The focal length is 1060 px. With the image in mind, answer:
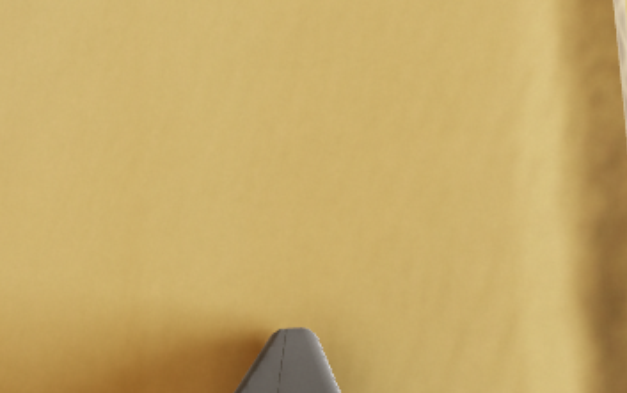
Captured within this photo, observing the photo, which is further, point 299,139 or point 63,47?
point 63,47

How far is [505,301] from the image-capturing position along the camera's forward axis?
0.348ft

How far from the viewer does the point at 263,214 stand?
130 millimetres

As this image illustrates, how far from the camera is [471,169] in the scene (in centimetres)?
11.3

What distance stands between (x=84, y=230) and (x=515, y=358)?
72mm

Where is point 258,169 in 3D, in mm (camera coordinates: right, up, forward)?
(-7, 3, 133)

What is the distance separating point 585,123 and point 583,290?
1.7 cm

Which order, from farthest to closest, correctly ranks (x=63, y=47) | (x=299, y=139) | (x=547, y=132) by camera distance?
1. (x=63, y=47)
2. (x=299, y=139)
3. (x=547, y=132)

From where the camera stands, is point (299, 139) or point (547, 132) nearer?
point (547, 132)

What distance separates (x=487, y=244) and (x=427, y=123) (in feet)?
0.055

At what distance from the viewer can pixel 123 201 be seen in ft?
0.484

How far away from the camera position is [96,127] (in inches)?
6.12

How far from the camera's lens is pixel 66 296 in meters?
0.150

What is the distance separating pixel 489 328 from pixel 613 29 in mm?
32

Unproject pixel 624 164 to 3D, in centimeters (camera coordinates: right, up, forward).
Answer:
(3.0, 0.3, 10.2)

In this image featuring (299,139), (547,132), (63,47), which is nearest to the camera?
(547,132)

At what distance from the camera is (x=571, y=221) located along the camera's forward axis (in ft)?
0.341

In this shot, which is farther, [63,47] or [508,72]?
[63,47]

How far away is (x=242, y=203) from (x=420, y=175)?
1.03 inches

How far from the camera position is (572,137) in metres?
0.106

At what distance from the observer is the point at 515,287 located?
0.347ft

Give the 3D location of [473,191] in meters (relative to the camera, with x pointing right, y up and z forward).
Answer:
(0.017, 0.001, 0.112)

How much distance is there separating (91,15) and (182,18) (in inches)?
0.82
